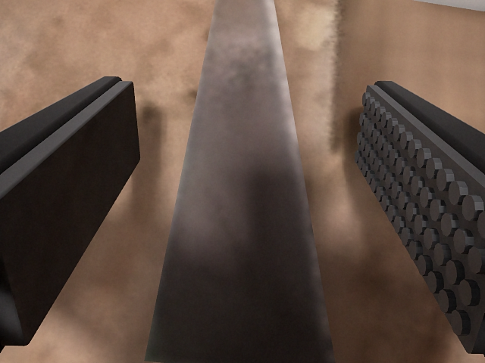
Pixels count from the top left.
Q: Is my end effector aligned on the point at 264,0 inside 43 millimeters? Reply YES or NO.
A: YES
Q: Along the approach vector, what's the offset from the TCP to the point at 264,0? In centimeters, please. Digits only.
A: 2.7
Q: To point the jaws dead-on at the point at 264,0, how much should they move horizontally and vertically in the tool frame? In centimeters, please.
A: right 0.5 / up 2.7
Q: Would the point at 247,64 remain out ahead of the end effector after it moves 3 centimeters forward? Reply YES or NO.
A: NO
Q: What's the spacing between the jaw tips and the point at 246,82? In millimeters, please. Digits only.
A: 13
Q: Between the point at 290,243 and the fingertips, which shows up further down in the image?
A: the point at 290,243
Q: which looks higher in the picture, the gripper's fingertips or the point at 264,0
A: the point at 264,0
